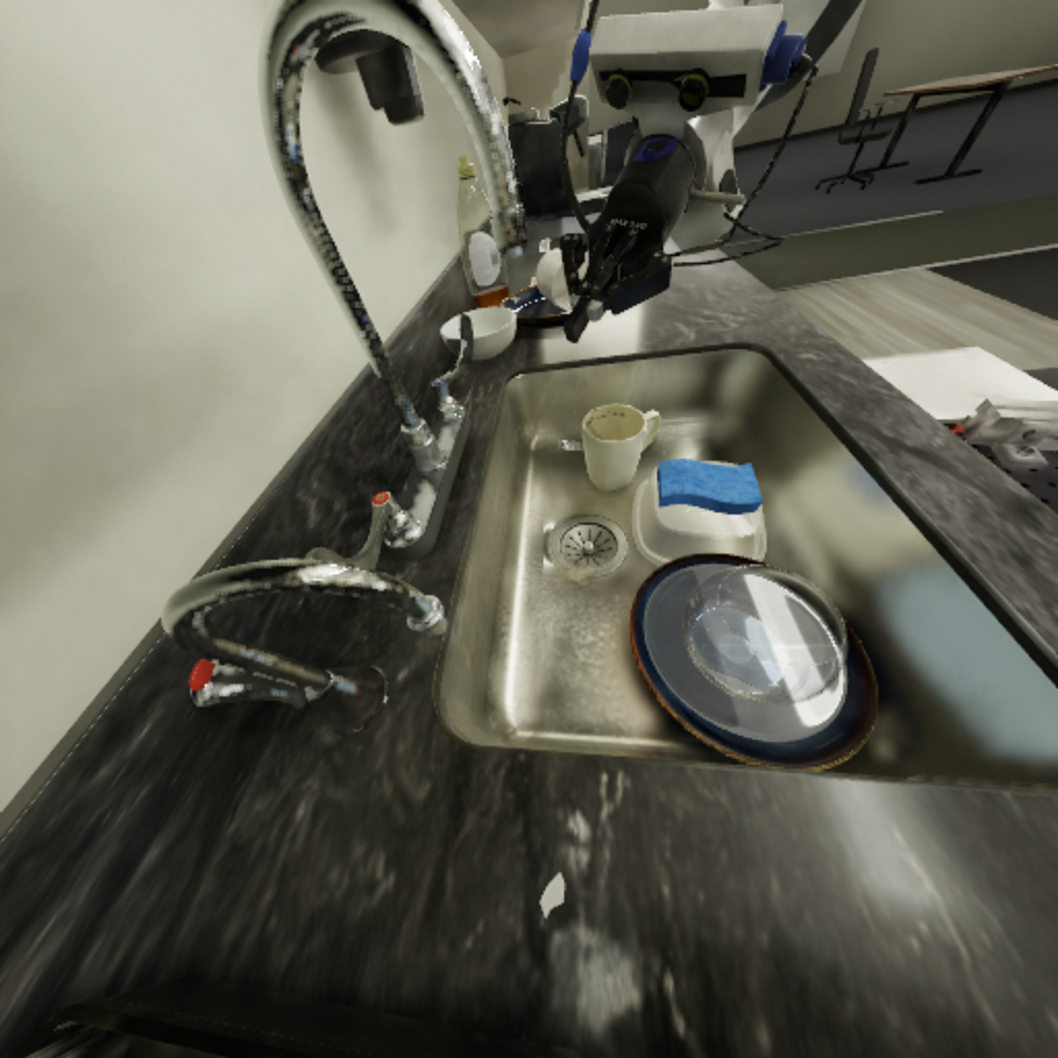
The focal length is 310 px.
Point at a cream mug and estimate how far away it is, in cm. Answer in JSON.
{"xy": [623, 424], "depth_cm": 49.6}
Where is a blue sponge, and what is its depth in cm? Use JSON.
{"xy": [728, 490], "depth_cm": 38.6}
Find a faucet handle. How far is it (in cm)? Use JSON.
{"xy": [461, 364], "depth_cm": 41.8}
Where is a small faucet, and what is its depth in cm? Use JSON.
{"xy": [350, 707], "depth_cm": 20.4}
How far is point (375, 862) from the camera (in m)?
0.175
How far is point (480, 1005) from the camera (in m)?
0.141
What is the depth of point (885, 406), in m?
0.337
